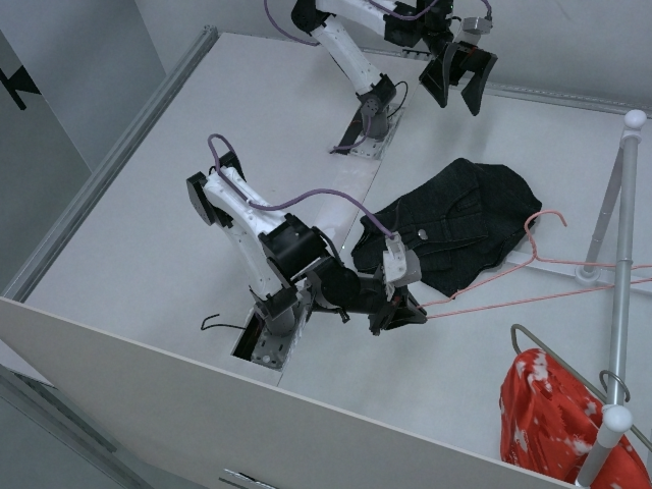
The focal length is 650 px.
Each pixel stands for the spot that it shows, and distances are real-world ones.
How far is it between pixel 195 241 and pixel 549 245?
83.5cm

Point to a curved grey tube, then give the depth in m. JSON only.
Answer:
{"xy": [523, 330], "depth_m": 0.950}

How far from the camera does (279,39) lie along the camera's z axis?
6.801 feet

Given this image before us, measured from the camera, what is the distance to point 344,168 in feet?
5.512

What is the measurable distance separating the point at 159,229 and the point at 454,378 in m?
0.818

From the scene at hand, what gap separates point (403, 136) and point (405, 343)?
0.610 meters

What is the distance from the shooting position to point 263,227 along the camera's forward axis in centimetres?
98.2

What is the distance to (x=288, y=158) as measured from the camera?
173.1 cm

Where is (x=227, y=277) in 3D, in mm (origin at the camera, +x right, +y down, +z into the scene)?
(-230, 78, 1530)

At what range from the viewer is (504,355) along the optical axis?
4.338ft

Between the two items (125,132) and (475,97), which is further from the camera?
(125,132)

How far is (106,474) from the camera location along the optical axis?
1.574m

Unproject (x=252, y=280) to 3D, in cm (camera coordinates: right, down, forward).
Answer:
(-14.4, 7.0, 127.1)

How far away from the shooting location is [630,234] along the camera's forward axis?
2.968 ft

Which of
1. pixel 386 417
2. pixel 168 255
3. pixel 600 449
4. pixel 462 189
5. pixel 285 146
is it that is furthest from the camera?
pixel 285 146

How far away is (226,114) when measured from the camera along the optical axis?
1.869 metres

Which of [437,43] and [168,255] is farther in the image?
[168,255]

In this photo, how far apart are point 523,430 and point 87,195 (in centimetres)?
126.8
